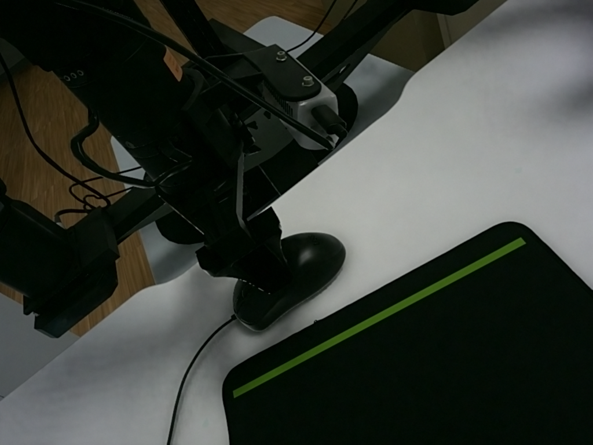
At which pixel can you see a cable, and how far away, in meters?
[197, 354], 0.387 meters

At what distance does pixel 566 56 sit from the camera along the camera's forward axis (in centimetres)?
42.9

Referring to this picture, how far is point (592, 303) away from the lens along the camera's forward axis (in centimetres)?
27.9

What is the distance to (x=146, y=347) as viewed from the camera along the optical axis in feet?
1.445

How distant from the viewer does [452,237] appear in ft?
1.181

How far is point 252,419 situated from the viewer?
33.6 centimetres

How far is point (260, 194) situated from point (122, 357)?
327 mm

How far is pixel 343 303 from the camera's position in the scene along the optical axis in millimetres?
368

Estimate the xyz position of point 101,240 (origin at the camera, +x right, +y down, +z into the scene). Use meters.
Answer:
(-0.226, 0.021, 0.507)

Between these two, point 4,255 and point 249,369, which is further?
point 4,255

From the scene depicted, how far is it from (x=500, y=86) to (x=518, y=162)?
11.2cm

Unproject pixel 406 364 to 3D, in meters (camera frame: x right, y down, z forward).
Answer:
(0.078, 0.101, 0.309)

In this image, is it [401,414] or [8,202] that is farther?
[8,202]

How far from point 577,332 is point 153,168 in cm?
28.2

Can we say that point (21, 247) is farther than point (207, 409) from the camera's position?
Yes

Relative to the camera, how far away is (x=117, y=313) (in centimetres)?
49.4

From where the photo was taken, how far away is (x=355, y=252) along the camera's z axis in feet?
1.298

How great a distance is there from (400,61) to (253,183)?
4.244 ft
